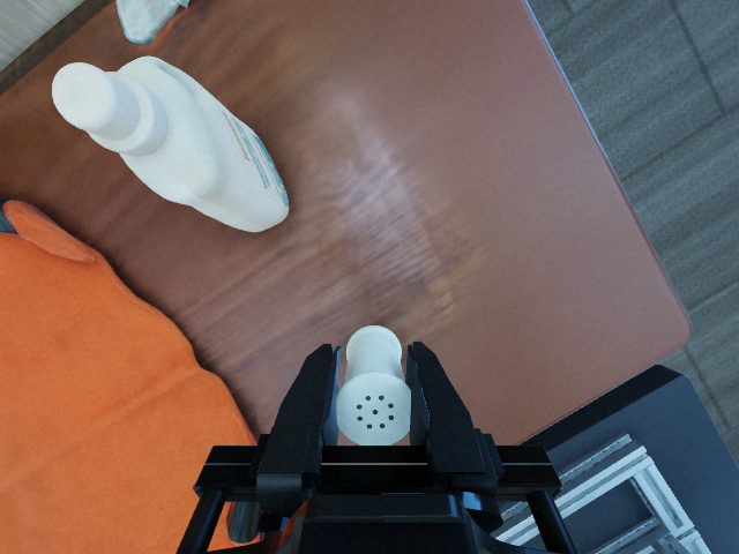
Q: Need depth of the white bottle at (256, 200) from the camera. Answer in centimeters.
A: around 11.4 cm
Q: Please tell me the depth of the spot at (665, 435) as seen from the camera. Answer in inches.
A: around 9.6 in
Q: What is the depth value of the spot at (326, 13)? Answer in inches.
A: around 5.7 in
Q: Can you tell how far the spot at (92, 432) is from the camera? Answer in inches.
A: around 6.8 in
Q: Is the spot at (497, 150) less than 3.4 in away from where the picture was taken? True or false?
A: false
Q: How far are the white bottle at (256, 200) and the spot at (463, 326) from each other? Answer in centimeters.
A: around 13.1 cm
